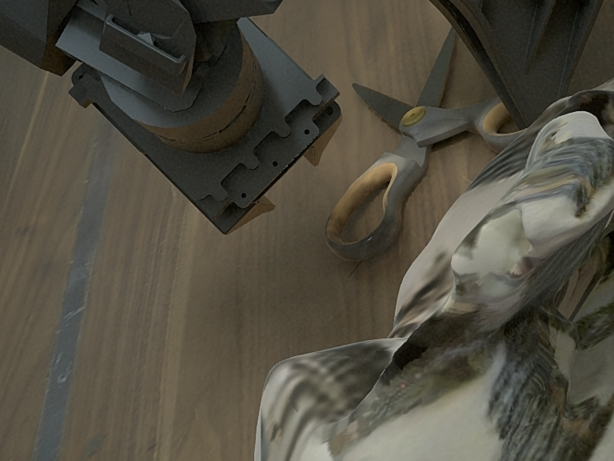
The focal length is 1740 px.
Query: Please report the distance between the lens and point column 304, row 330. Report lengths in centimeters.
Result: ~85.7 cm
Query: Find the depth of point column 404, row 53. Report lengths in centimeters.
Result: ~102.3 cm
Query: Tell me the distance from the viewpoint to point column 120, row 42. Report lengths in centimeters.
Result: ~62.5 cm
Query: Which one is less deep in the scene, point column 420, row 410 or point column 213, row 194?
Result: point column 420, row 410
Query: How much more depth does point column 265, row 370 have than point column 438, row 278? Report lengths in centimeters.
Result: ~21.1 cm
